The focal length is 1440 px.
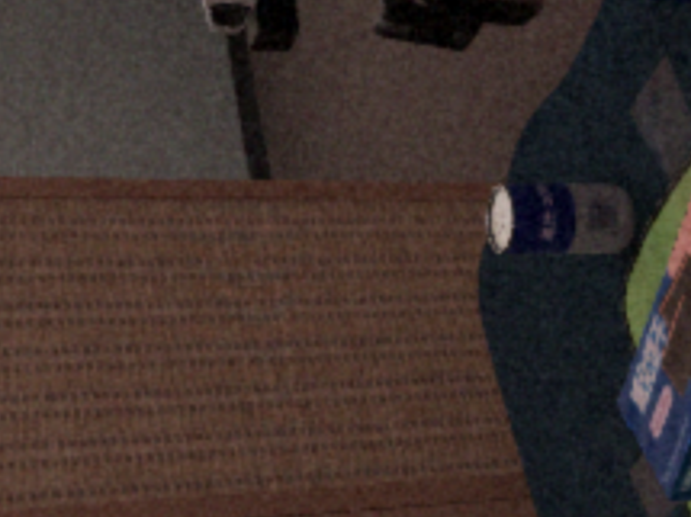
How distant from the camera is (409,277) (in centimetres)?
179.3

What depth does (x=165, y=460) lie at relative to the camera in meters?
1.543

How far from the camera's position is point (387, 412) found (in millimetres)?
1643

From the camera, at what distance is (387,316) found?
1.742 m

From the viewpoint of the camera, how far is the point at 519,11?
2.787 ft

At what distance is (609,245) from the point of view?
3.580 feet

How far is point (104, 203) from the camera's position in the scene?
1775 mm

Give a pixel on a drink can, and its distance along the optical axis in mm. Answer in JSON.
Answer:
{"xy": [596, 226], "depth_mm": 1078}

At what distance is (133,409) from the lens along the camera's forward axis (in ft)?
5.181

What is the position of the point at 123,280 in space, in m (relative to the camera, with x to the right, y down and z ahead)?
(-0.252, 0.025, 1.698)
